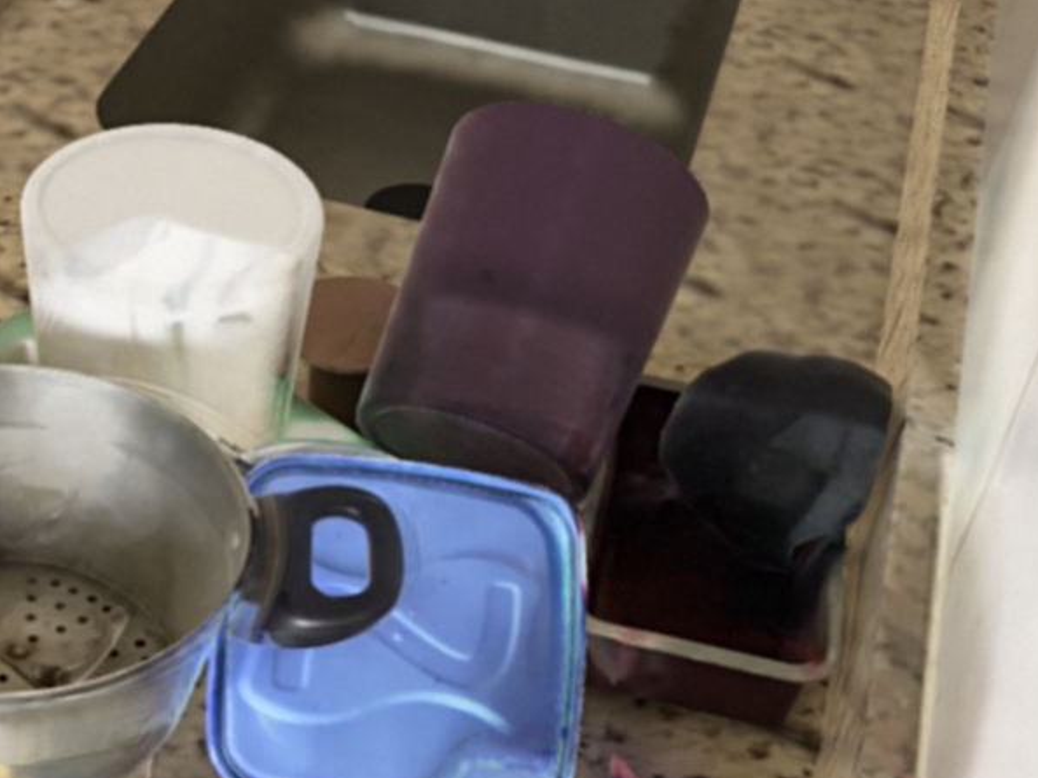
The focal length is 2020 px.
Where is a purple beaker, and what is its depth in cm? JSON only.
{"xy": [560, 205], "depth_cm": 88.2}
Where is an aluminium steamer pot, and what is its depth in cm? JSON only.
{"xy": [72, 749], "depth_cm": 68.9}
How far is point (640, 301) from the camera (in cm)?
89.3
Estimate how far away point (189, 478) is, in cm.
77.3
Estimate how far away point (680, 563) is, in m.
0.96
